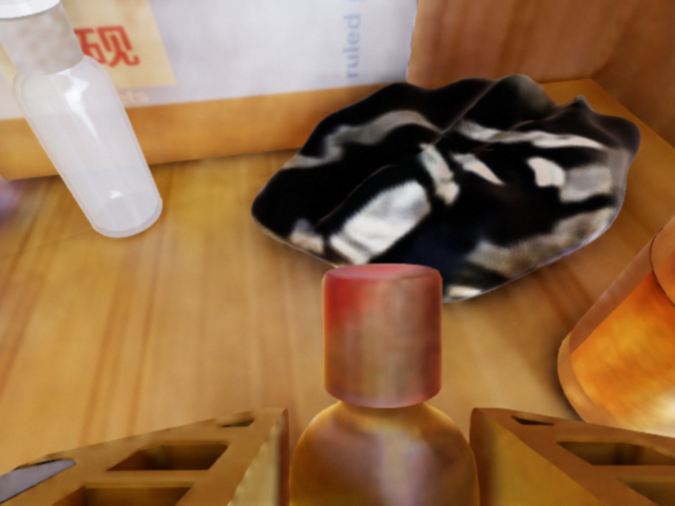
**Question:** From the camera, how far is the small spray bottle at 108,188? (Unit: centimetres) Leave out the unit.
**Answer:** 14.6

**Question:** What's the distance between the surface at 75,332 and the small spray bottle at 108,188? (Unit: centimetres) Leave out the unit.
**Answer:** 5.3

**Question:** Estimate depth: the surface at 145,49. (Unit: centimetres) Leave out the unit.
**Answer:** 15.5

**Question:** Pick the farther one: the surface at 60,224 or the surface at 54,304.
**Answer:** surface at 60,224

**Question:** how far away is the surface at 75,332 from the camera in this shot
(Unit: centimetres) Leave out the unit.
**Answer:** 13.9

